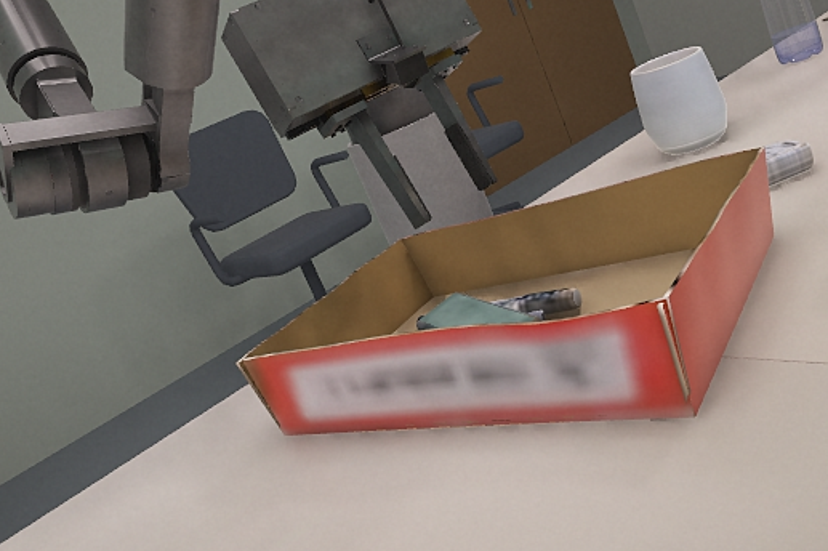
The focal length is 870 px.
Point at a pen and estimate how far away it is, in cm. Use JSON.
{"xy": [540, 300], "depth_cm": 65.5}
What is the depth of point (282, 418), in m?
0.638
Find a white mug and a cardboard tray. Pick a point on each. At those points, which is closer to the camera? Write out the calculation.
White mug: pixel (670, 80), depth ≈ 94.1 cm
Cardboard tray: pixel (622, 250), depth ≈ 70.6 cm
Compare the depths: 70.6 < 94.1
Closer: cardboard tray
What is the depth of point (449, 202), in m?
1.206
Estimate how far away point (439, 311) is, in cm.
63.2
